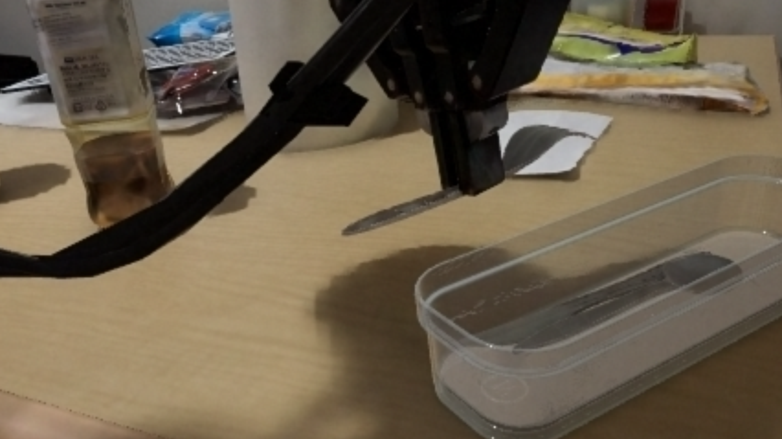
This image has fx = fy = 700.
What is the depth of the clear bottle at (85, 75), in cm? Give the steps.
Physical span ≈ 6.7 cm
Edges: (50, 86), (144, 58)
Span in pixels = √((144 − 50)² + (86 − 58)²) = 98 px
Distance from the camera = focal length × physical span / span in pixels = 700 × 6.7 / 98 = 47.9 cm
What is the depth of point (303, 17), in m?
0.58
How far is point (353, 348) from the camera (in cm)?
36.3
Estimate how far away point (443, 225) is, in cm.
48.1
